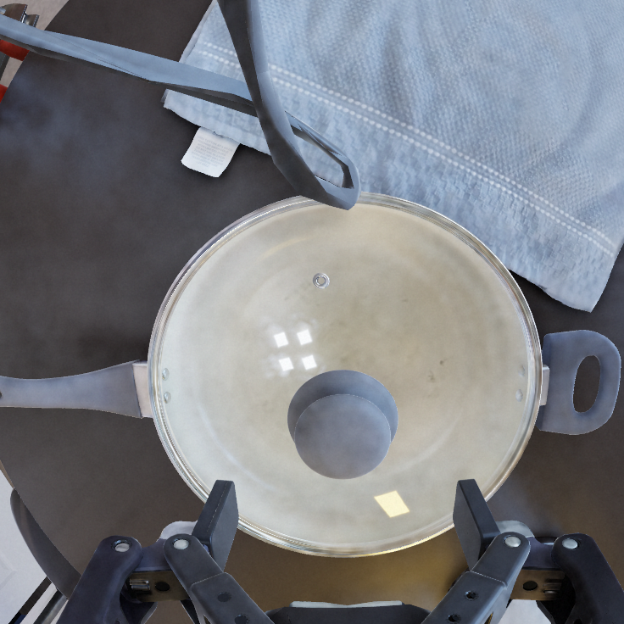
Query: Which of the glass lid seen at column 397, row 405 or the pan seen at column 105, row 393 is the shorter distance from the camera?
Result: Going with the glass lid.
Query: camera to pixel column 69, row 443 distance pls
Result: Approximately 38.0 cm.
Query: For pixel column 415, row 186 and pixel column 131, row 478, whose distance to the camera is larger?
Result: Pixel column 131, row 478.
Query: Pixel column 186, row 185: more than 50 cm from the lens or not?
Result: No
Query: In three-dimensional space, how far apart are the glass lid seen at column 397, row 405 and the pan seen at column 105, row 393?
Result: Close to 21.0 cm.
Query: Is distance camera to pixel column 287, row 75 smaller than 60 cm?
Result: Yes
Query: What's the distance from my viewpoint to pixel column 103, row 193?
Result: 32.6 cm or so.
